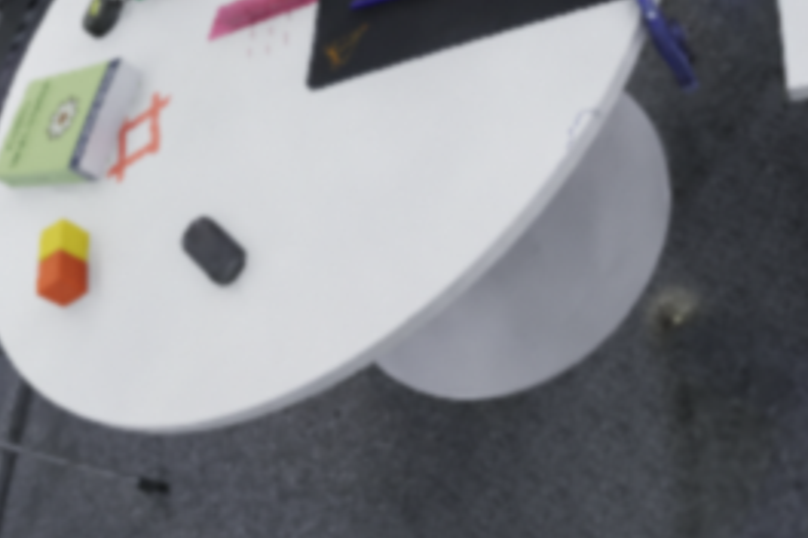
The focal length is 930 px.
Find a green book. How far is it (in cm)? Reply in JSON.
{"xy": [74, 120], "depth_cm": 129.6}
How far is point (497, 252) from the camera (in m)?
0.849
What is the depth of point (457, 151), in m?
0.908
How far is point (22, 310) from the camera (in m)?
1.251
